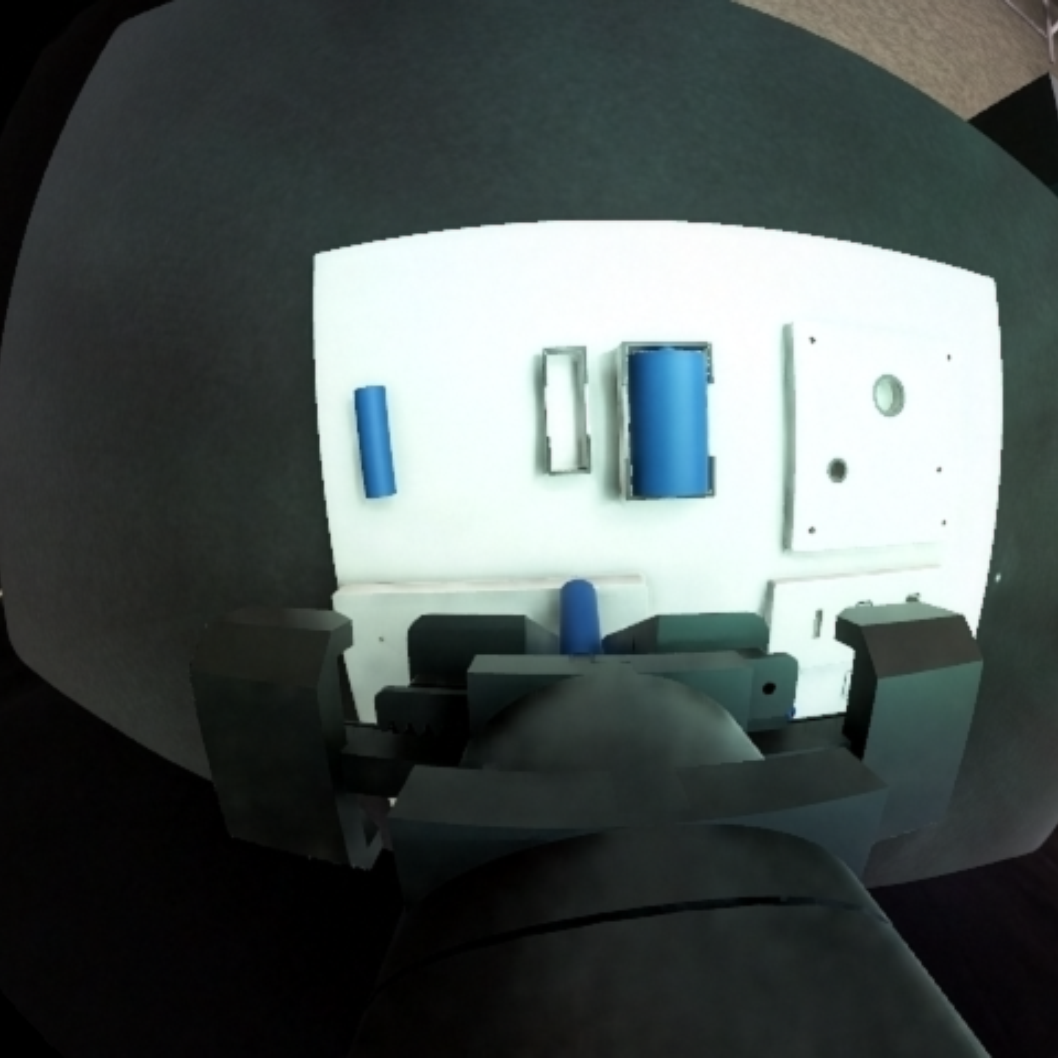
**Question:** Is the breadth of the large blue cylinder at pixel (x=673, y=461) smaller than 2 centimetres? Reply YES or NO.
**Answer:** NO

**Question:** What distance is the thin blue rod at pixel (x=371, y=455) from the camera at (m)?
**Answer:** 0.207 metres

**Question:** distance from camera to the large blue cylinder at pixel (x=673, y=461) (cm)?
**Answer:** 19.0 centimetres

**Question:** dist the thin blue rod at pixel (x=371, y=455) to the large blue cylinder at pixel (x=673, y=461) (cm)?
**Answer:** 12.8 centimetres

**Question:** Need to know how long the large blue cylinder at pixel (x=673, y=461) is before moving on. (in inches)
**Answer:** 2.3 inches

